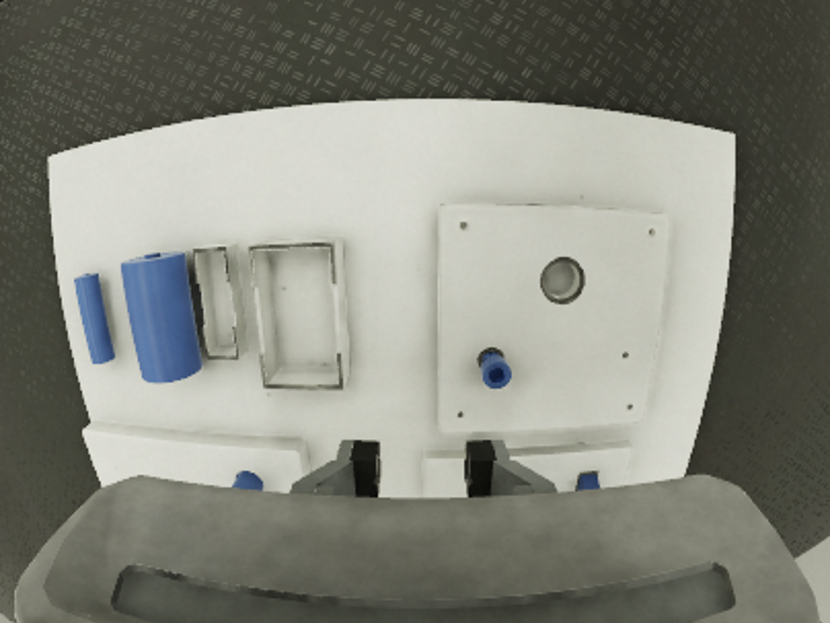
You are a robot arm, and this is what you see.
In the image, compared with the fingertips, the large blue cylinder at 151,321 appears higher.
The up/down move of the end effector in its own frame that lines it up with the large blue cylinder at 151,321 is 49 millimeters up.
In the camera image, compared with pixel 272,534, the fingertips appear higher.
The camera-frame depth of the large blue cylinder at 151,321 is 172 millimeters.
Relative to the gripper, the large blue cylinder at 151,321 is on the left.
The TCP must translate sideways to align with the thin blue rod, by 178 millimeters to the left.
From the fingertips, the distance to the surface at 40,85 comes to 308 millimeters.
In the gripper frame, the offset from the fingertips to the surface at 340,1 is 39 millimeters to the left, 197 millimeters up and 56 millimeters forward.
